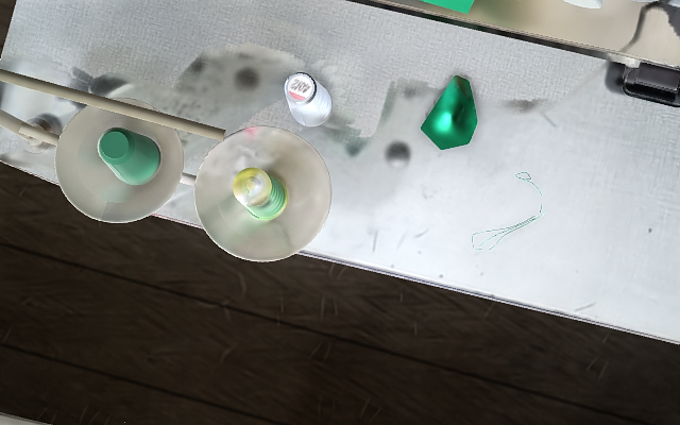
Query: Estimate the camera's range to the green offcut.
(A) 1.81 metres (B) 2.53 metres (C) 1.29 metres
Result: A
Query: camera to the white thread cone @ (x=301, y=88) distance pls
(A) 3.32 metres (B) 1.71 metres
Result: B
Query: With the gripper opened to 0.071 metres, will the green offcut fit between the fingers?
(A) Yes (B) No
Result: A
